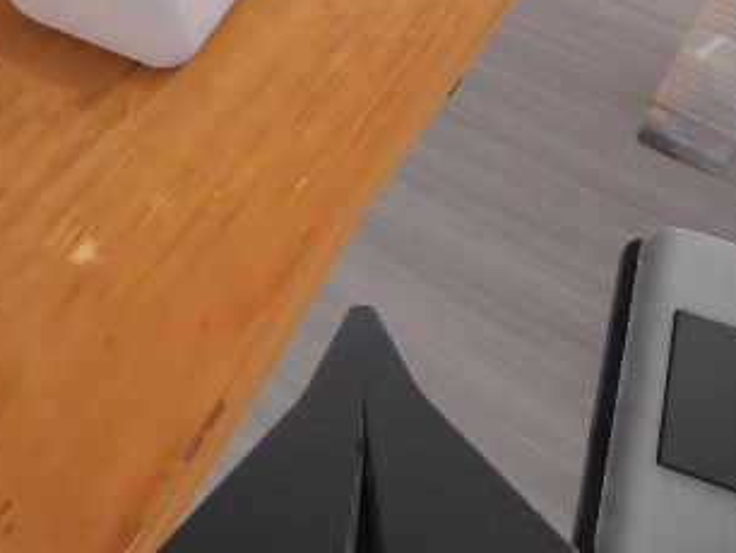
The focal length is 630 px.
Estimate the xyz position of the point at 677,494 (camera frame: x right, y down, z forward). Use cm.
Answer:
(35.9, 24.2, 80.8)

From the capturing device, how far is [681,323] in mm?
864

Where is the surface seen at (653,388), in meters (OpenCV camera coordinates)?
(0.358, 0.130, 0.849)

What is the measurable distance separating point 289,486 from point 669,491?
85.6 cm

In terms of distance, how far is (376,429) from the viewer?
73 millimetres

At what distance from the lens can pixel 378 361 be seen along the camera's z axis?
90mm

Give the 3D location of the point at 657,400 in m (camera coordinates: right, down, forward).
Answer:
(0.360, 0.143, 0.842)

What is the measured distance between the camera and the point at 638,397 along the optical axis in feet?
2.800

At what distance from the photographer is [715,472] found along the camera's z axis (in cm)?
80.8

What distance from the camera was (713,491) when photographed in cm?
80.9

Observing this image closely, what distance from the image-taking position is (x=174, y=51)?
1.175ft

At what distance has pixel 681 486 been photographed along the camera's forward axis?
31.91 inches

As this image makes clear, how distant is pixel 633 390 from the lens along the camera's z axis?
862 millimetres
